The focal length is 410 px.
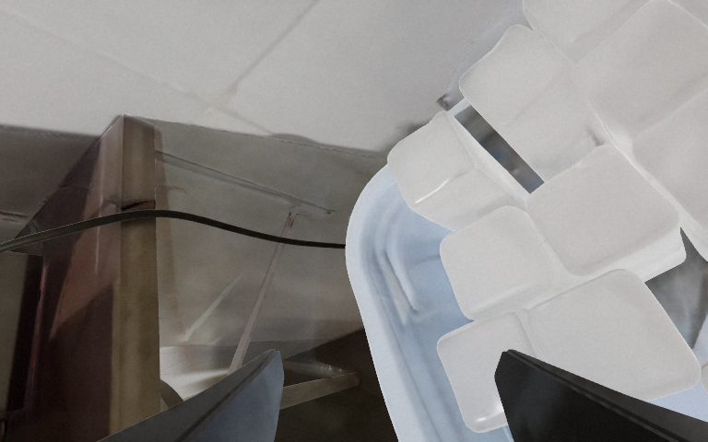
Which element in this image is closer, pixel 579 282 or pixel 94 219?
pixel 579 282

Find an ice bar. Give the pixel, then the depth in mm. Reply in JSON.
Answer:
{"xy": [609, 212], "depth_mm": 149}

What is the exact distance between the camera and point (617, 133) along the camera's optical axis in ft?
0.58

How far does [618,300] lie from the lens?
0.14 meters

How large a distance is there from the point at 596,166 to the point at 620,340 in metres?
0.06

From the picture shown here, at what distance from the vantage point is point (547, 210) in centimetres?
16.2

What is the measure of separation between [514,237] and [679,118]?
6.9 cm

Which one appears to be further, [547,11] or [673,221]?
[547,11]

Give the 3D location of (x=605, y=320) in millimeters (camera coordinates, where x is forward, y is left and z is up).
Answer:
(139, -85, -34)

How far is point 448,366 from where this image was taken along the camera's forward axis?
0.17 meters

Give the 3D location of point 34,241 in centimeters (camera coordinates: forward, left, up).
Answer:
(29.0, 22.5, -1.5)

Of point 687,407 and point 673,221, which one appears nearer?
point 673,221

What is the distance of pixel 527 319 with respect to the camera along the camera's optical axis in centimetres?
15.6

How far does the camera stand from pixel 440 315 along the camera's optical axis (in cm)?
27.8

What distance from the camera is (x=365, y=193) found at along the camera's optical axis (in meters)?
0.28

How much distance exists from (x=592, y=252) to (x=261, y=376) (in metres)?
0.13

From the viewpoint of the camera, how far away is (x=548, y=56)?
0.583 feet

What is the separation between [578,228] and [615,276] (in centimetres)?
2.2
